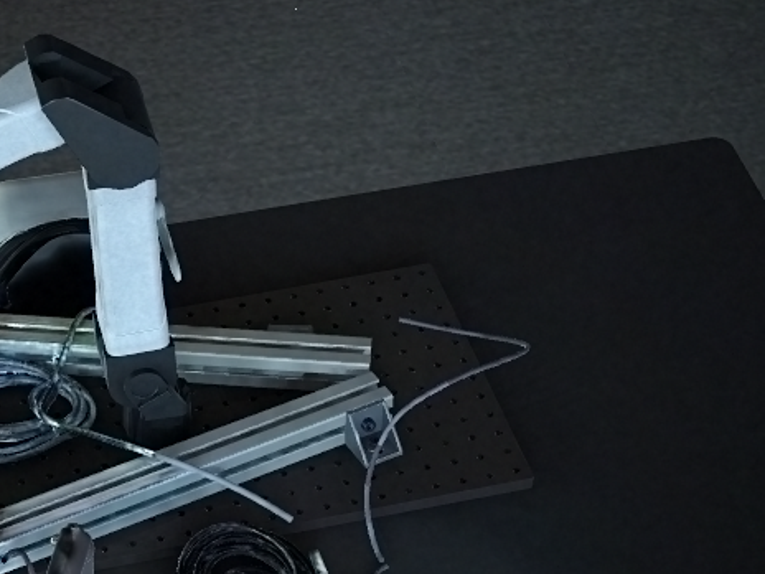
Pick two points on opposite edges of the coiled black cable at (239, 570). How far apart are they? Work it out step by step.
Actual span ≈ 11.9 cm
Edges: (176, 570), (314, 570)
Span in pixels = 314 - 176 = 138 px
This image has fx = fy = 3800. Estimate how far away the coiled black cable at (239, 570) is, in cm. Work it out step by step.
Depth = focal length · actual span / span in pixels = 3800 · 11.9 / 138 = 327.7 cm
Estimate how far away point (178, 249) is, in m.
3.642
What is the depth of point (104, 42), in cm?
510.5
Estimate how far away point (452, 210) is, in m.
3.694
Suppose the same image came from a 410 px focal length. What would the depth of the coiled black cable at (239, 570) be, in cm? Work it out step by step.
Depth = focal length · actual span / span in pixels = 410 · 11.9 / 138 = 35.4 cm
